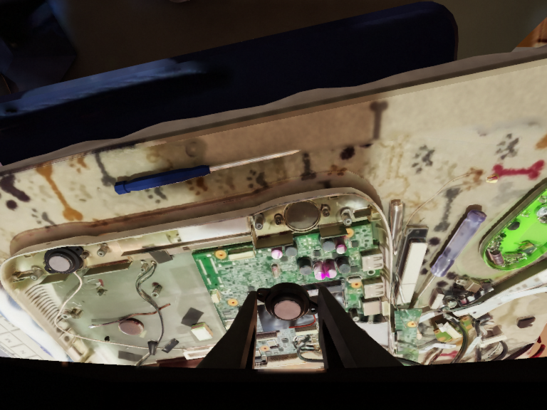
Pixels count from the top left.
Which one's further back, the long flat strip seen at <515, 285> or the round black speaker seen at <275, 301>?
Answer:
the long flat strip
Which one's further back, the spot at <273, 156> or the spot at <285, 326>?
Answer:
the spot at <285, 326>
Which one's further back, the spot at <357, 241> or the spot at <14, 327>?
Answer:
the spot at <14, 327>
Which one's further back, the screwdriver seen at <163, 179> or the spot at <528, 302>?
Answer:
the spot at <528, 302>
